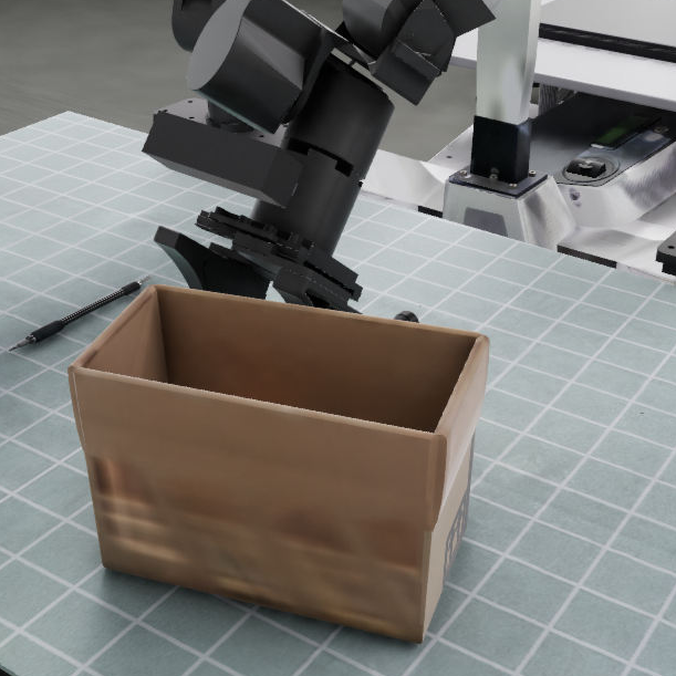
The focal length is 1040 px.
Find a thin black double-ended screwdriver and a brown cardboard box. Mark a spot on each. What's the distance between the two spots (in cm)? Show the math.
Thin black double-ended screwdriver: pixel (80, 313), depth ≈ 81.1 cm
Brown cardboard box: pixel (241, 401), depth ≈ 48.8 cm
Offset across the image ≈ 19.7 cm
Depth offset = 81.1 - 48.8 = 32.3 cm
Straight-line distance = √(offset across the image² + depth offset²) = √(19.7² + 32.3²) = 37.8 cm
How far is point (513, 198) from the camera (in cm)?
101.1
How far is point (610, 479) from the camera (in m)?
0.663
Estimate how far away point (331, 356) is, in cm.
57.5
